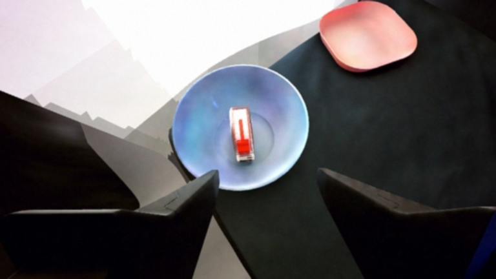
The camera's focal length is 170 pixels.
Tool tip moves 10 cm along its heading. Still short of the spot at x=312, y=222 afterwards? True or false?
false
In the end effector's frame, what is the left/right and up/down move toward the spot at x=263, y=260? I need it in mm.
4 mm right and 143 mm down
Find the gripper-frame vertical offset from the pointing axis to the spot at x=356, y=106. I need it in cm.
2.6 cm up
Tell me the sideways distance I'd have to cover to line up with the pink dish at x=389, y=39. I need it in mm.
225 mm right
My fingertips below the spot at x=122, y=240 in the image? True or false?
false
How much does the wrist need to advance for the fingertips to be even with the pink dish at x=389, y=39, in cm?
23.8 cm
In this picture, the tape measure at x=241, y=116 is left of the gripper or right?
left
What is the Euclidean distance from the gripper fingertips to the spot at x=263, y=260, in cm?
15.4 cm
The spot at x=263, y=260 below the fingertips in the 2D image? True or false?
true
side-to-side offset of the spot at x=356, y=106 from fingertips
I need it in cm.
14.8 cm right
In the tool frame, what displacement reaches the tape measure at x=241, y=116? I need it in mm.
22 mm left, 24 mm up and 90 mm forward
